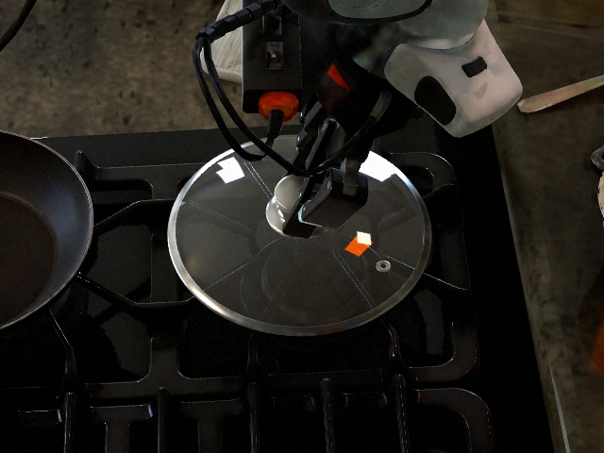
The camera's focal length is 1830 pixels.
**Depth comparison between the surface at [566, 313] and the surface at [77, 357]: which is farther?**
The surface at [77, 357].

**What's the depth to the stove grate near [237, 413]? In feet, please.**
Its depth is about 4.2 ft.

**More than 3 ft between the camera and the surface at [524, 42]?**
yep

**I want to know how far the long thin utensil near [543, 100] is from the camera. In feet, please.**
Roughly 4.2 ft.

